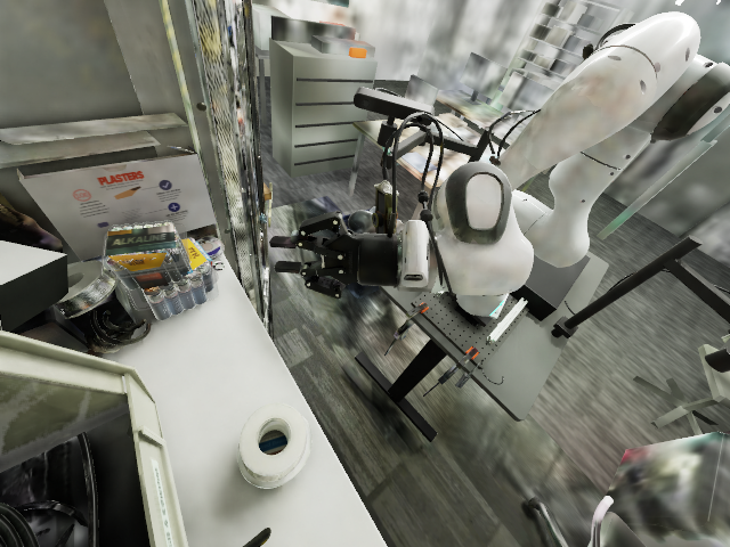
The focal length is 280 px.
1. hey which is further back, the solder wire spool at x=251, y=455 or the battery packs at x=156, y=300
The battery packs
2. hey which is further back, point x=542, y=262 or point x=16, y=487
Point x=542, y=262
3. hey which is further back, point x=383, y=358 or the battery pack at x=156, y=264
Point x=383, y=358
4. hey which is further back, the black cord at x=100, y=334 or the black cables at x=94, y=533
The black cord
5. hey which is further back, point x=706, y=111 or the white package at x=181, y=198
Point x=706, y=111
